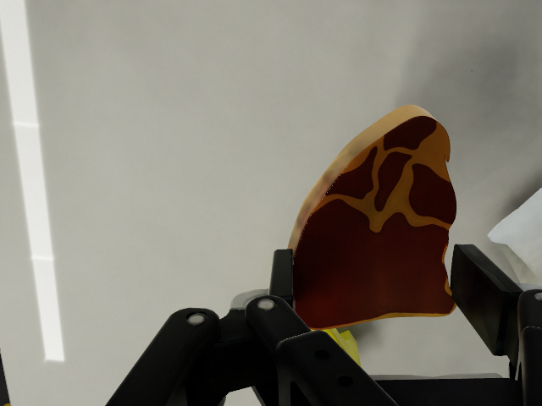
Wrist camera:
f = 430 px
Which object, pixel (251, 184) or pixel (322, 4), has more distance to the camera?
pixel (251, 184)

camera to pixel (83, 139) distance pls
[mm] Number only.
223

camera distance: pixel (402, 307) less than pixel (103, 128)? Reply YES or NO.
YES.

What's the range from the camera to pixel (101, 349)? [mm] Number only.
287

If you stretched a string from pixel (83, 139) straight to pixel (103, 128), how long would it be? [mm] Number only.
13

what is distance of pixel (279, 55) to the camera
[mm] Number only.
203

